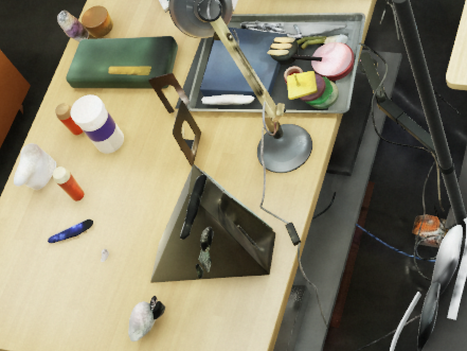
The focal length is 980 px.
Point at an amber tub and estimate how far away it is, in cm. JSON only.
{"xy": [100, 18], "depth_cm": 279.9}
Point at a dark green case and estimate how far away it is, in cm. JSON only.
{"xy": [154, 55], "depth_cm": 268.7}
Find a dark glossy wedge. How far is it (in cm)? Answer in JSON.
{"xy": [210, 218], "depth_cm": 220.5}
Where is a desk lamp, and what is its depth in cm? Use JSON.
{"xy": [213, 9], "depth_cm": 212.1}
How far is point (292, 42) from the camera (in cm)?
262.1
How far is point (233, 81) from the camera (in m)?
2.603
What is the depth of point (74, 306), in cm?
242.4
